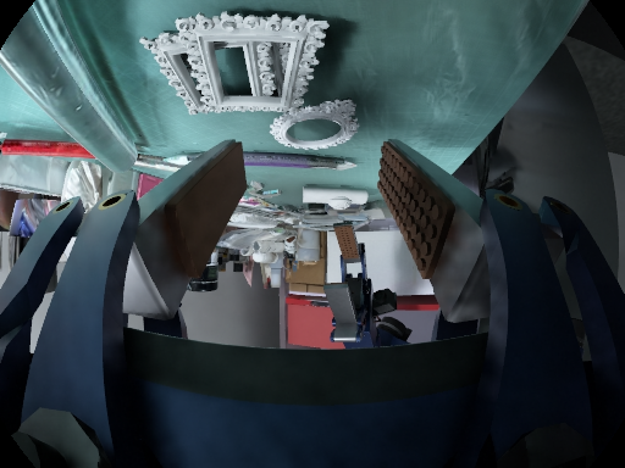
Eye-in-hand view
How far away from the viewer does point (220, 388) sit? Report lengths in cm. Return JSON.
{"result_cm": 1.6}

Camera-to-point (195, 356) range? Report lengths in cm. Return JSON.
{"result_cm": 1.9}

Need depth of the clear acrylic roller located at (76, 100) from the camera. Report lengths in cm. Return JSON.
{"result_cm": 4.5}

what depth is the red stylus located at (77, 151) at
Report lengths in cm. Return JSON.
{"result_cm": 9.2}

Find the distance between point (564, 256) and the camera. Report lengths in cm. Return JSON.
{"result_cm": 45.8}

